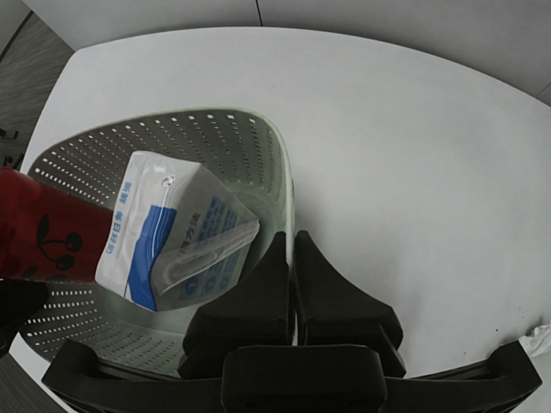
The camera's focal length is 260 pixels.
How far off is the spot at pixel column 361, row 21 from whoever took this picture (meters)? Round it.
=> Somewhere near 0.25 m.
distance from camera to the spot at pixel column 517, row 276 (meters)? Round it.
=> I'd estimate 0.19 m.
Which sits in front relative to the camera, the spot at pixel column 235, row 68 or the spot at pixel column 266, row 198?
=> Pretty sure it's the spot at pixel column 266, row 198.
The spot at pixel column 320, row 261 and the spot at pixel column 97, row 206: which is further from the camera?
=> The spot at pixel column 97, row 206 sits farther back.
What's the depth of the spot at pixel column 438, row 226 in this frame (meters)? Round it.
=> Estimated at 0.21 m.
